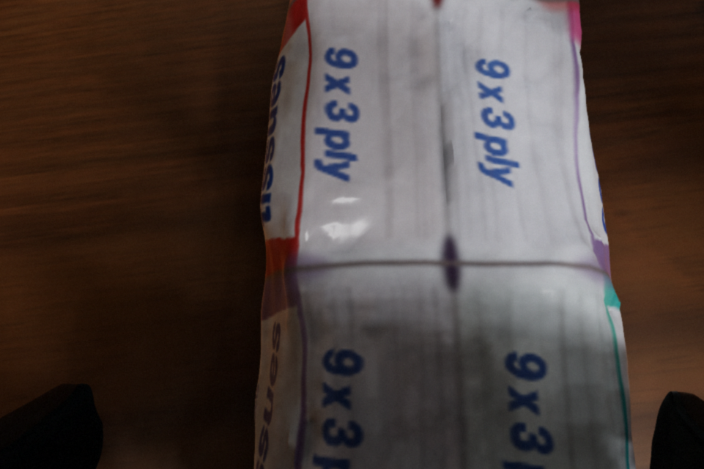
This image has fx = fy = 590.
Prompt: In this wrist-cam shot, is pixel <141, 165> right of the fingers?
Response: no

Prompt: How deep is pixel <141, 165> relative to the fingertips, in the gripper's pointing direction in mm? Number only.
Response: 90

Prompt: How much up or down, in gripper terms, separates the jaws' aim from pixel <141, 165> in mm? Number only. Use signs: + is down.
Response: -9

